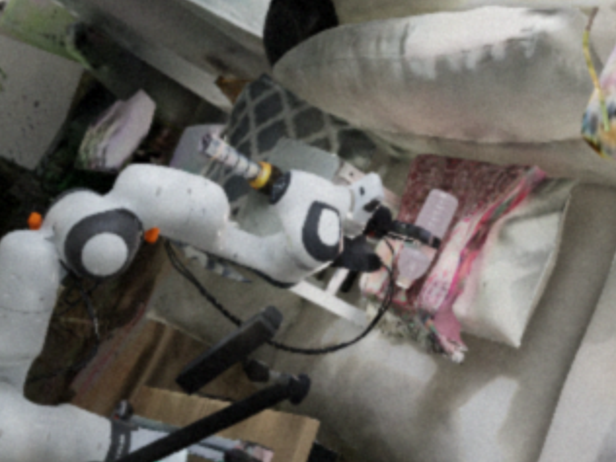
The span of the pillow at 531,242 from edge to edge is 0.13 meters.
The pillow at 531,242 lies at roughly 1.72 meters from the camera.
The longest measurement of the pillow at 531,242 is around 0.33 meters.
